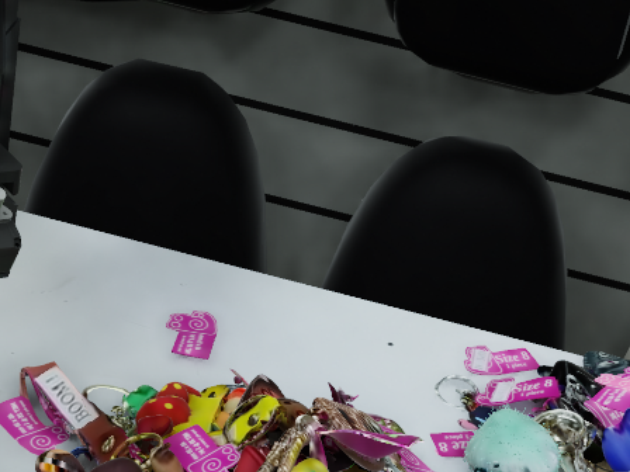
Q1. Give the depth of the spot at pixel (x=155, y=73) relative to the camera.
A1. 2.31 metres

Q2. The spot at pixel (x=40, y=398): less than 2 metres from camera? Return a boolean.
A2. true

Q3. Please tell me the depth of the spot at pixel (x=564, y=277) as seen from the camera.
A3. 2.33 metres

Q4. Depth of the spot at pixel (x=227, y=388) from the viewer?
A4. 1.12 metres

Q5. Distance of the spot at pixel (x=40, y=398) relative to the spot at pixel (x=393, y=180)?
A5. 1.21 metres

